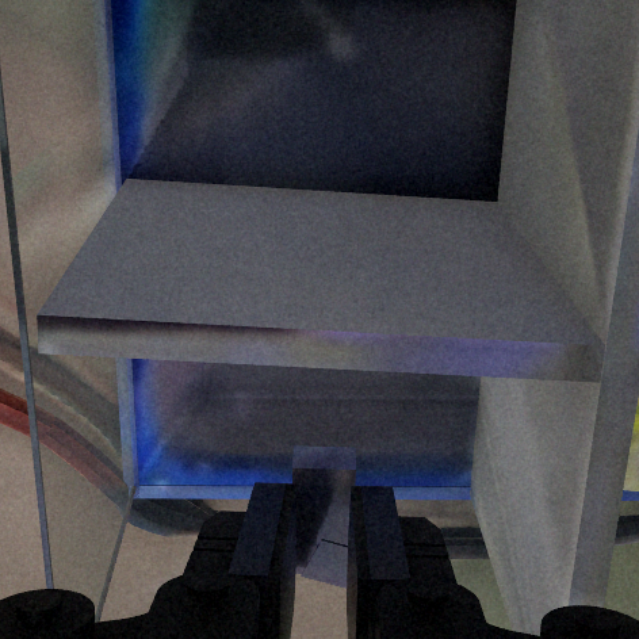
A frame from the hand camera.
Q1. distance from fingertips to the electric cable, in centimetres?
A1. Approx. 12.2 centimetres

